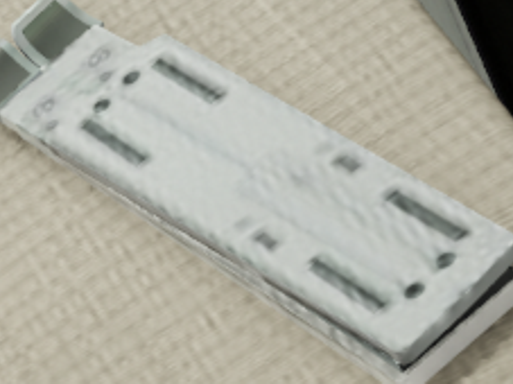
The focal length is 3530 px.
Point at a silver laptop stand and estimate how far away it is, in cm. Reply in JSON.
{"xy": [204, 143], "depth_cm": 128.9}
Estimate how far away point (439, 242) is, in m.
1.201
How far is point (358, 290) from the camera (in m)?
1.200
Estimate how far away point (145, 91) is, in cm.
132.4
